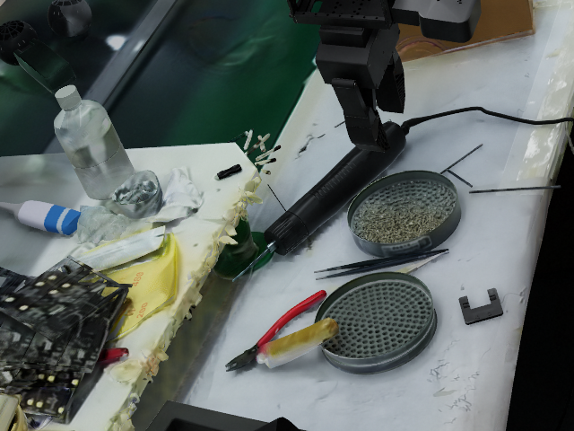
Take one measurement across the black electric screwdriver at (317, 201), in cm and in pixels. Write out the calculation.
Actual span ≈ 3.6 cm
Edges: (308, 191), (330, 217)
Span in the image = √((330 - 308)² + (217 - 191)²) = 34 px
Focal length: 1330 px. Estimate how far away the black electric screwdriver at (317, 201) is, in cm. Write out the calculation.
Depth = focal length × actual span / span in the image = 1330 × 3.6 / 34 = 140.8 cm
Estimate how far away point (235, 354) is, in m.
1.293
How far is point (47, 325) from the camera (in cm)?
121.0
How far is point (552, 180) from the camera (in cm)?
137.5
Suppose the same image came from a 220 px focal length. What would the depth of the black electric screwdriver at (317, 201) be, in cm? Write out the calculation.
Depth = focal length × actual span / span in the image = 220 × 3.6 / 34 = 23.3 cm
